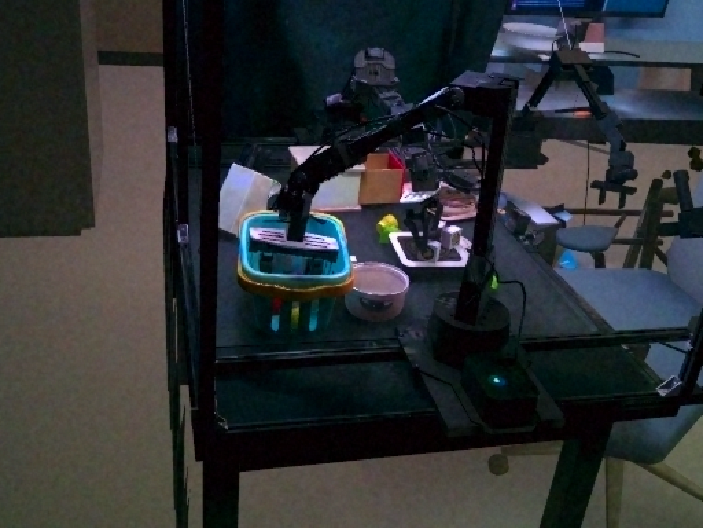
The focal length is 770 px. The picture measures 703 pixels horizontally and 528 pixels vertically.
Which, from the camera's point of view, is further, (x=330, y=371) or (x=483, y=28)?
(x=483, y=28)

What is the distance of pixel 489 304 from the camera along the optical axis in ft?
4.076

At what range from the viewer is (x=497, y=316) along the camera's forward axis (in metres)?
1.211

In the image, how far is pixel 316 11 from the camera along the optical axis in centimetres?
210.8

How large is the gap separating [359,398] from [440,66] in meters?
1.288

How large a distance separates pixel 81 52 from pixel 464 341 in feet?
7.292

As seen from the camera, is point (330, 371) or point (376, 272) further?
point (376, 272)

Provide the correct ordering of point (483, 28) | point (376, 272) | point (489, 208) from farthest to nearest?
point (483, 28) → point (376, 272) → point (489, 208)

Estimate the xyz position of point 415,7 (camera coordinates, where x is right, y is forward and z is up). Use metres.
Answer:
(0.171, 2.061, 0.687)

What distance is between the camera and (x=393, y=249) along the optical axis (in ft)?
5.173

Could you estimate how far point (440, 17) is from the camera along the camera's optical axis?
210.1 centimetres

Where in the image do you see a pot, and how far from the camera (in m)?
[386, 300], 1.338 m

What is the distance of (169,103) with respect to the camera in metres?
2.010

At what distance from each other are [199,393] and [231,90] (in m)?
1.240

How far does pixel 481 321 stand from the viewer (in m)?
1.195

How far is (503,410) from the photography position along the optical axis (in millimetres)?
1080

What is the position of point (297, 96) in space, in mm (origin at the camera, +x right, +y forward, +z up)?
(-152, 2156, 468)

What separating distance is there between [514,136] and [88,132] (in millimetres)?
1714
